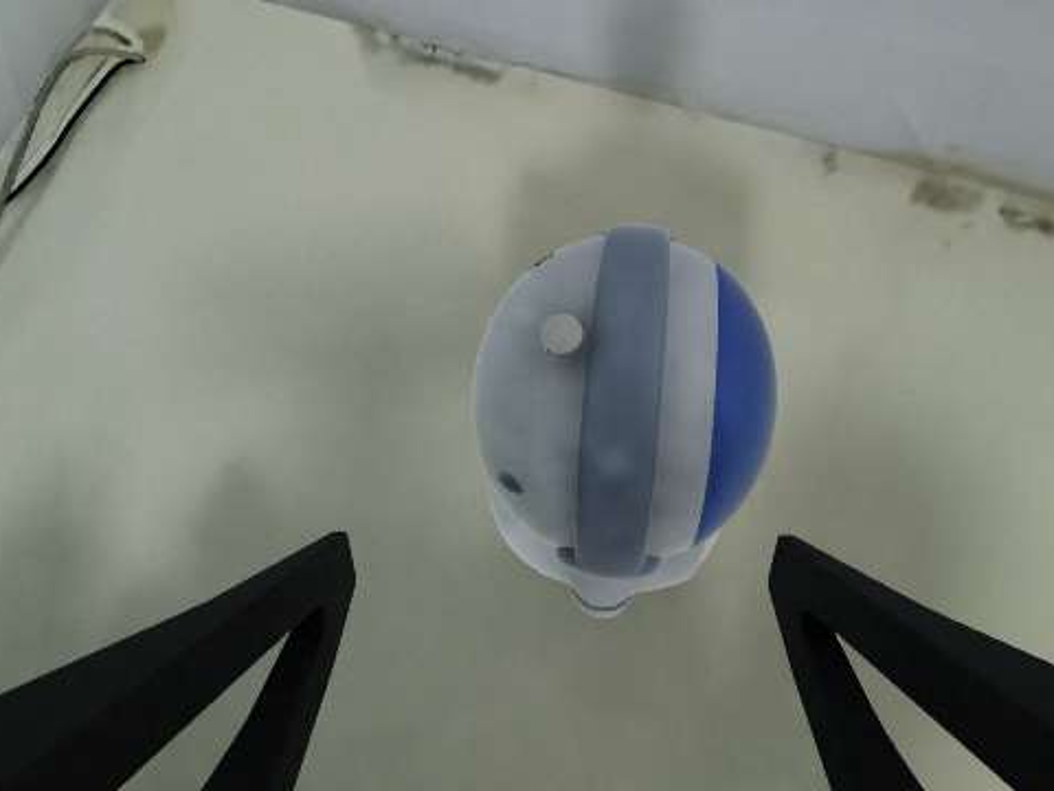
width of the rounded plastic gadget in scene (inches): 3.2
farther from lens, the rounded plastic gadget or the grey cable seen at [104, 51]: grey cable
